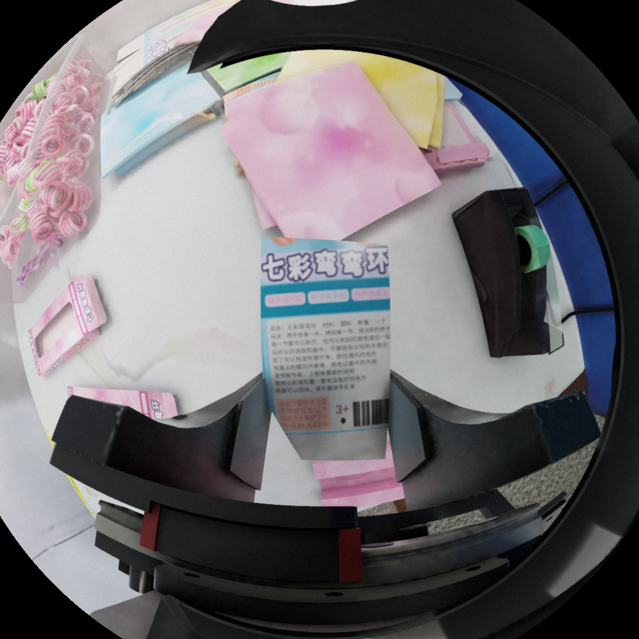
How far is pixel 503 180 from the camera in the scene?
8.65 inches

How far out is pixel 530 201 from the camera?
160mm

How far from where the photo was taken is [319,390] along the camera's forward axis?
12.7 centimetres

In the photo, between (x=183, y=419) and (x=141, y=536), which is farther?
(x=183, y=419)

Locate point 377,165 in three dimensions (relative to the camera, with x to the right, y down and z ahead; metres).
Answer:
(0.050, -0.135, 0.195)

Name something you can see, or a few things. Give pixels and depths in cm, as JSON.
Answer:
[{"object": "blue printed block", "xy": [343, 330], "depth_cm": 12.7}, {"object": "green tape roll", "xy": [532, 238], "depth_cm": 14.7}, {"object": "pink sheet", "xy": [358, 150], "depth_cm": 19.4}, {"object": "black tape dispenser", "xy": [488, 256], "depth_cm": 19.0}, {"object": "empty pink window box", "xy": [83, 314], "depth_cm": 22.0}]

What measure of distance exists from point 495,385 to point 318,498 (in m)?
0.227

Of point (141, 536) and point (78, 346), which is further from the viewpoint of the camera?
point (78, 346)

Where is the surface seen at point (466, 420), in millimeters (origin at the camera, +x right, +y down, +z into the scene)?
(42, 29, 62)

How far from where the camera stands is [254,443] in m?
0.105

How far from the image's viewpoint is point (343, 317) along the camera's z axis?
12.7 centimetres

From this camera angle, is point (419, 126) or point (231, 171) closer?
point (419, 126)

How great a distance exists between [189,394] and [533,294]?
14.04 inches

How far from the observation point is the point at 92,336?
233 mm

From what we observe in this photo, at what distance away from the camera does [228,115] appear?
196mm

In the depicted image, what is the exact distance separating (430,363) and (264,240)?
0.614ft

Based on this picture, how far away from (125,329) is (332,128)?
0.305 metres

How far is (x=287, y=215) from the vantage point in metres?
0.200
